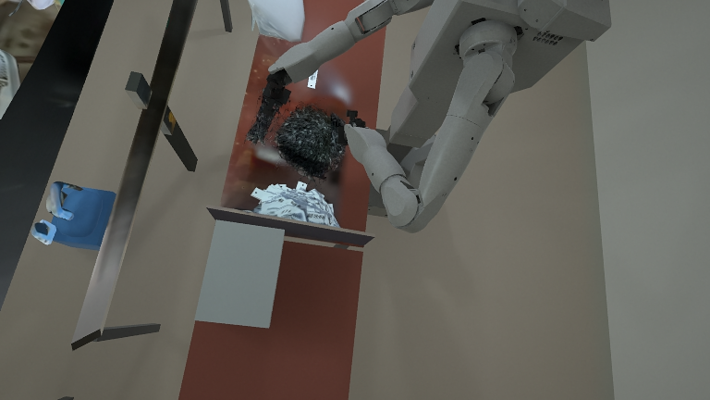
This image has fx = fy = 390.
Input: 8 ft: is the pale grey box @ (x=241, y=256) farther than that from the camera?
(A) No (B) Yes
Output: A
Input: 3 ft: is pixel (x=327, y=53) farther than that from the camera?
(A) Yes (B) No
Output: A
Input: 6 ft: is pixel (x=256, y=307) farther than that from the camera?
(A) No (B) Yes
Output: A
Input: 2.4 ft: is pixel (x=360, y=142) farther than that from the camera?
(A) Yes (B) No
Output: A
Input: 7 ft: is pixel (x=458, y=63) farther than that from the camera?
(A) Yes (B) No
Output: B
